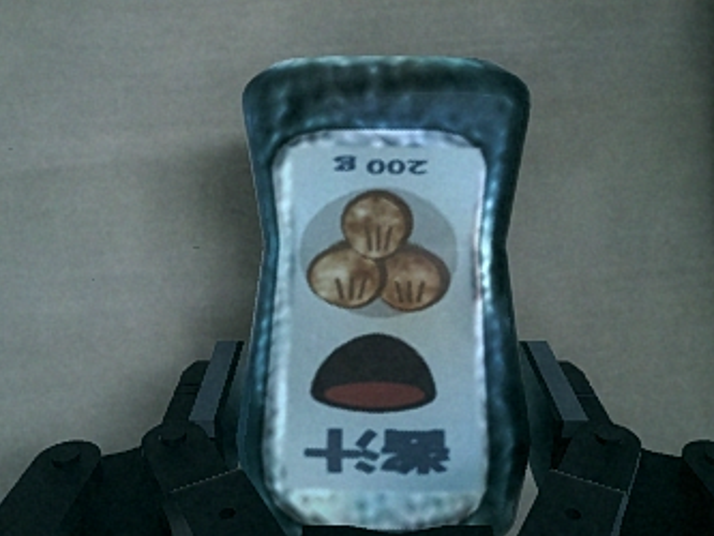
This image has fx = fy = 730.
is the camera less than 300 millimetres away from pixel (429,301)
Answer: Yep.
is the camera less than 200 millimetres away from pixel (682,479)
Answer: Yep.
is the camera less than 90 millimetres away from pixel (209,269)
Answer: Nope.
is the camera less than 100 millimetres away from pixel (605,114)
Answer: Nope.
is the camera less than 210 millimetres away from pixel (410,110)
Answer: Yep.
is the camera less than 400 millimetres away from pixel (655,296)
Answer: Yep.
